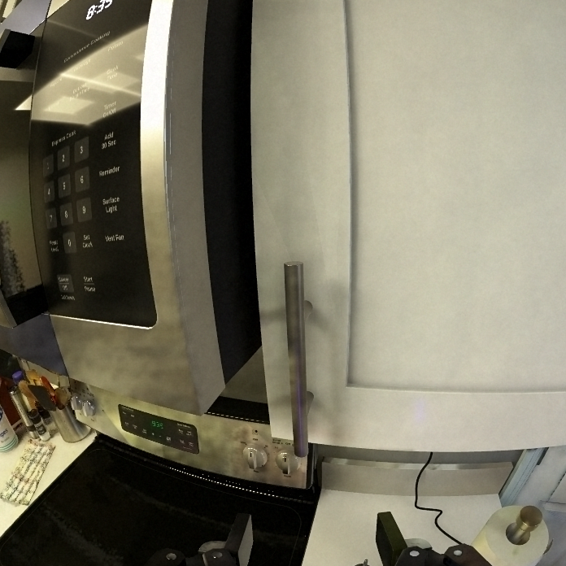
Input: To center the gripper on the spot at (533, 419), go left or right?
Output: right
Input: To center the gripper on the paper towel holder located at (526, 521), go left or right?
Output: right
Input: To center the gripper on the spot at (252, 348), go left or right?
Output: left
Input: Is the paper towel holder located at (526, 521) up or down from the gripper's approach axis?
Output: down
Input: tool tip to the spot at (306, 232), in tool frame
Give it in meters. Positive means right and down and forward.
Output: (-0.005, -0.177, 0.035)
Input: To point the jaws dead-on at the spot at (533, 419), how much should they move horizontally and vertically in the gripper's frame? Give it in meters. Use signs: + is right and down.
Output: (0.194, -0.032)
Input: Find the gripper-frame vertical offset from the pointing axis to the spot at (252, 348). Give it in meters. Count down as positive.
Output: -0.100
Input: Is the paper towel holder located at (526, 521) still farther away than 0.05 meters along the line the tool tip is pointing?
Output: Yep.
